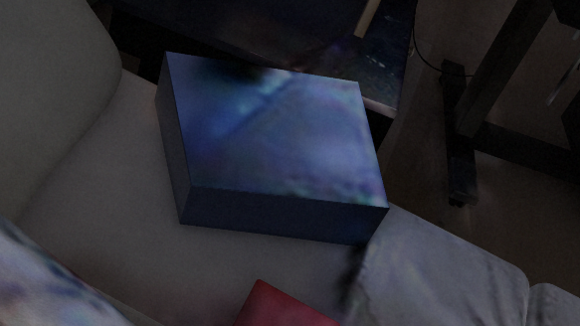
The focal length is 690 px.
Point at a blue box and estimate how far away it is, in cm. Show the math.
Position in the image: (229, 149)
Edges: (161, 136), (378, 163)
Size in the image = sqrt((378 - 161)^2 + (163 - 136)^2) = 219 px
Actual size ≈ 34.0 cm
Distance from the camera = focal length * actual size / size in the image = 690 * 34.0 / 219 = 107.1 cm
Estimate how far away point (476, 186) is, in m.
1.712
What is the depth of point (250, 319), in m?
0.851
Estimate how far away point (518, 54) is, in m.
1.707
